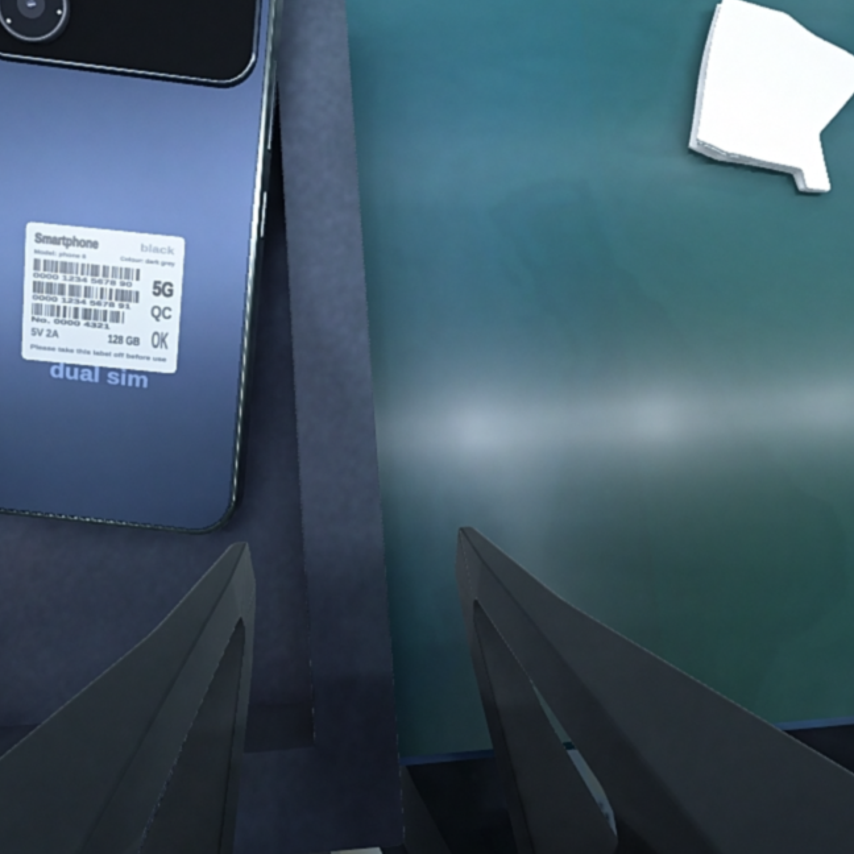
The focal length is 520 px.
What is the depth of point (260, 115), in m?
0.130
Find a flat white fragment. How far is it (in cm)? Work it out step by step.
Position in the image: (787, 92)
Opposite edges: (699, 70), (834, 115)
Size in the image = √((834 - 699)² + (115 - 70)²) = 142 px
Physical size ≈ 4.6 cm
Distance from the camera = focal length · physical size / size in the image = 520 · 4.6 / 142 = 16.8 cm
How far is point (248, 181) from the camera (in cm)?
13.1
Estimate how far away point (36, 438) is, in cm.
13.8
